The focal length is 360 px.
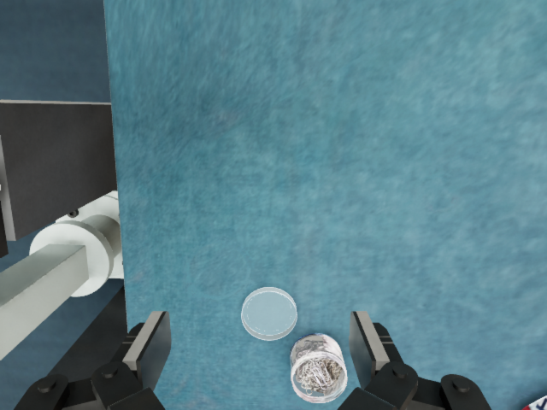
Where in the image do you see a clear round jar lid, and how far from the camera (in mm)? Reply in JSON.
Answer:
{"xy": [275, 312], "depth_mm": 396}

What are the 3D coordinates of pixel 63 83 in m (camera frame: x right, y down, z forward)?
(-0.605, -0.351, 1.039)

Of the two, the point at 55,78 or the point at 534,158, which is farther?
the point at 55,78

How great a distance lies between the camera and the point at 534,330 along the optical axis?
0.40m

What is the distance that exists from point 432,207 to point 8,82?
3.935 feet

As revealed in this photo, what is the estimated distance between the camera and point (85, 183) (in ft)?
1.69

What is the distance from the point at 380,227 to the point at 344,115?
0.12 meters

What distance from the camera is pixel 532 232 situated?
0.37 meters

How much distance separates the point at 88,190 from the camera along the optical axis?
20.63 inches

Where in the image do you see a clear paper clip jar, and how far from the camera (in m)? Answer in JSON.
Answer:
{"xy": [314, 342], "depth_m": 0.387}

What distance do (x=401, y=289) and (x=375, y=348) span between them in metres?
0.27

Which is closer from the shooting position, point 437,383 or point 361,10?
point 437,383

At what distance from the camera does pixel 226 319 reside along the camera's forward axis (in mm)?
400

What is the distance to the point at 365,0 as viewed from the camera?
1.038 ft

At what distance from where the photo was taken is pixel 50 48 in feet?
3.33

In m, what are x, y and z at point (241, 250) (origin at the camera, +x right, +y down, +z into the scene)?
(-0.034, 0.048, 0.378)

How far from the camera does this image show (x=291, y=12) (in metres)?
0.32

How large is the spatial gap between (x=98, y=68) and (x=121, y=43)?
82.6 centimetres

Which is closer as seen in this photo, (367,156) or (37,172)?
(367,156)
